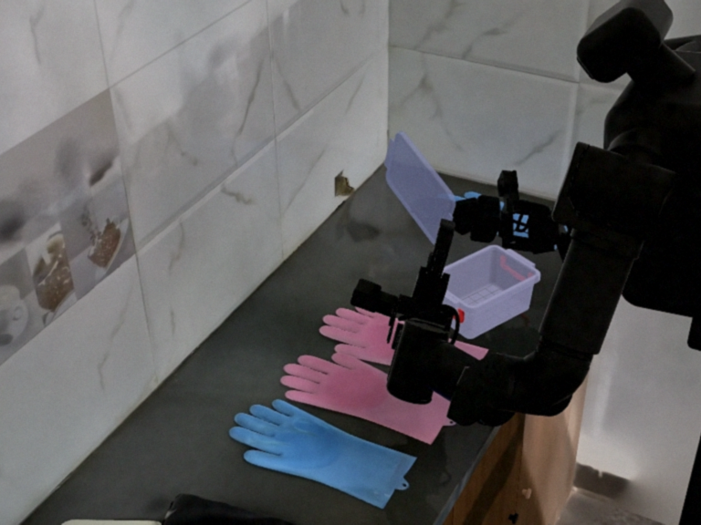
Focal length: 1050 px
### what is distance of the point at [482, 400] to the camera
around 1.44 m

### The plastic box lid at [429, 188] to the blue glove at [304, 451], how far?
around 0.54 m

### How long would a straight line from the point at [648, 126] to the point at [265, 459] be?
around 0.82 m

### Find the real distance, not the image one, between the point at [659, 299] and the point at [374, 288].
around 0.47 m

